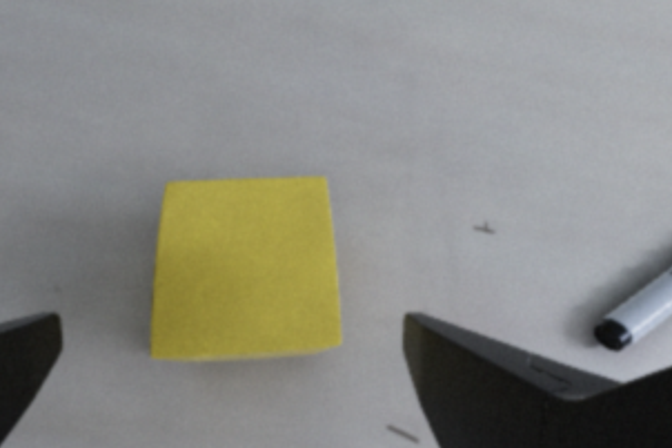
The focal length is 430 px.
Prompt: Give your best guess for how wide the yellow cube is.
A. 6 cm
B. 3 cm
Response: A

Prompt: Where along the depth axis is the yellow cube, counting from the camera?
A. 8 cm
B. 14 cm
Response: B

